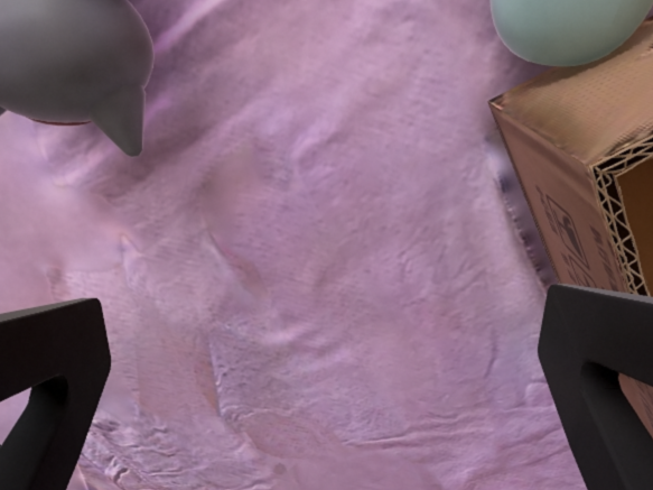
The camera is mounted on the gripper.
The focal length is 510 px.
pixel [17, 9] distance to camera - 125 mm
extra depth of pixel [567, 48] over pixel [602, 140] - 34 mm
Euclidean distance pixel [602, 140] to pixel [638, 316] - 65 mm
